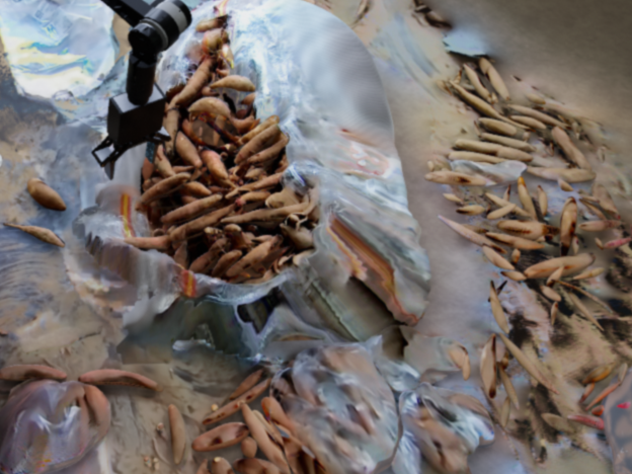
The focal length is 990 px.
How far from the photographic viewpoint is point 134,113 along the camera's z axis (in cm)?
172.5

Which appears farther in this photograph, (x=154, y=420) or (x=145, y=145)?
(x=145, y=145)

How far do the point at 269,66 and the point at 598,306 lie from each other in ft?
3.037

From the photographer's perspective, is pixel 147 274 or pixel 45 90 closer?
pixel 147 274

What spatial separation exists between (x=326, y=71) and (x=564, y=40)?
83.7cm

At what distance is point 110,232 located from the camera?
189.9 cm

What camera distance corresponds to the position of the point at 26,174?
197.9 cm

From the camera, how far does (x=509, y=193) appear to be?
226.1 centimetres

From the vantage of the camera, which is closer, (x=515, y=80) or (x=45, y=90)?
(x=45, y=90)

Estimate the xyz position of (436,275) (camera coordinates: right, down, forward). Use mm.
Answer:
(261, 85, 2153)

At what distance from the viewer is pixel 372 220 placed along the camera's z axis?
1.940 m

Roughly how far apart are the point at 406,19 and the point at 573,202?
0.608 meters

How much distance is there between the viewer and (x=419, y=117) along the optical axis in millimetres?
2322

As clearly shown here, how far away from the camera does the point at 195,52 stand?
2.029m

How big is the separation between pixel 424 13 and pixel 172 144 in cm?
83.1

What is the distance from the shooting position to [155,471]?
1.808 m

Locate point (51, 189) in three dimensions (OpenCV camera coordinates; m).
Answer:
(-0.520, -0.093, 1.942)
